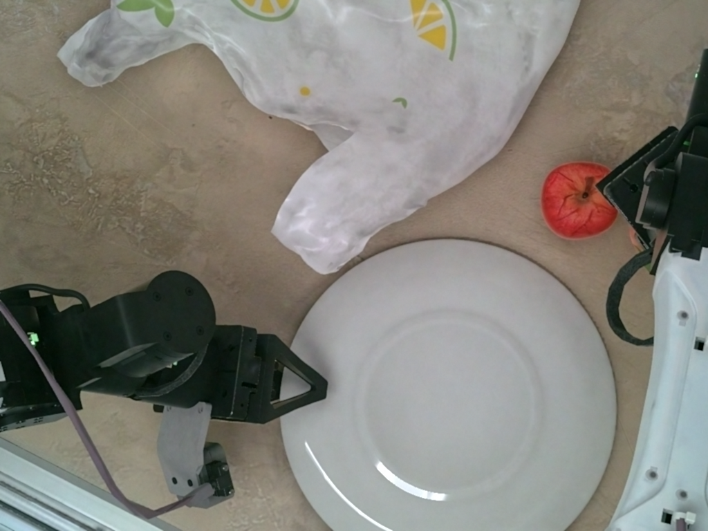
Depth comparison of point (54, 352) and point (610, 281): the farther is point (610, 281).
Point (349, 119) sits 1.25 m from the camera.
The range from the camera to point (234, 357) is 1.17 m.
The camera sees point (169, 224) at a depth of 1.31 m.
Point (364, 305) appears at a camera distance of 1.27 m.
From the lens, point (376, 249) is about 1.30 m away.
